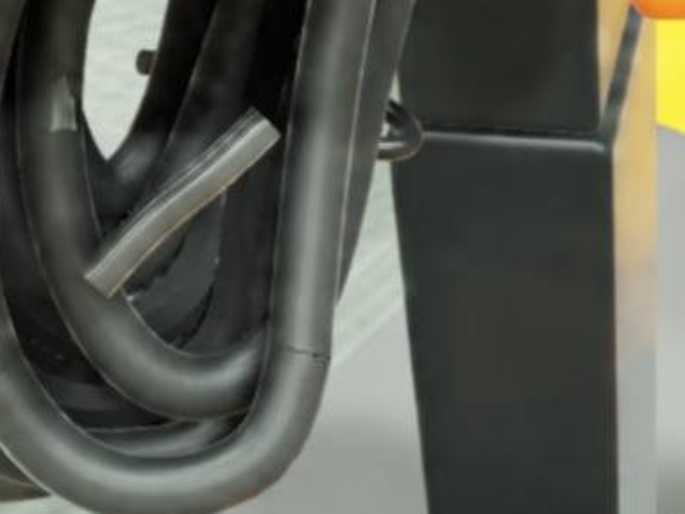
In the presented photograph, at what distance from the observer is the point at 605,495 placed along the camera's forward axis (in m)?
0.52

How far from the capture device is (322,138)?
259mm

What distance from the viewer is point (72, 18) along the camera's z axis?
10.08 inches

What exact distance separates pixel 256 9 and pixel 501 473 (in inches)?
10.70

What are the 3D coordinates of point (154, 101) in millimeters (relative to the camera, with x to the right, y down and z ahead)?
(-26, -21, 282)

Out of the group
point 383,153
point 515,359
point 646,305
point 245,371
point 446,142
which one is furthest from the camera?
point 646,305

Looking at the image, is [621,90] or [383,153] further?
[621,90]

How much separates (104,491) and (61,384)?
20mm

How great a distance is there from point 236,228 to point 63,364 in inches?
1.15

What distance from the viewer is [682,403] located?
3.808ft

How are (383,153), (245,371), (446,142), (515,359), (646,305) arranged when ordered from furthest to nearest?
1. (646,305)
2. (515,359)
3. (446,142)
4. (383,153)
5. (245,371)

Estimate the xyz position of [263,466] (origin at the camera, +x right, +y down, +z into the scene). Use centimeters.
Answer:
(-1.0, 2.6, 25.6)

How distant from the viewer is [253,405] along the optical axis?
0.856 feet

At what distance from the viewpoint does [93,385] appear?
26.9 cm

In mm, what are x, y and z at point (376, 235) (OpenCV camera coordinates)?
(21, -14, 1298)

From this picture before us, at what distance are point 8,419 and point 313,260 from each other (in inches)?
1.68

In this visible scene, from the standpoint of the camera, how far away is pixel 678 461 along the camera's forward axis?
112.9 centimetres

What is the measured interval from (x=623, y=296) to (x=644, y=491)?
0.12 metres

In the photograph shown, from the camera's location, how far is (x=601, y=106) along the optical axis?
0.45 meters

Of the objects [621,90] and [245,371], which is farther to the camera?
[621,90]

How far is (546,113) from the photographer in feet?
1.48

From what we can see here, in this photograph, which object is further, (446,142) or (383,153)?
(446,142)

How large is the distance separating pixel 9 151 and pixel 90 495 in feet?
0.15
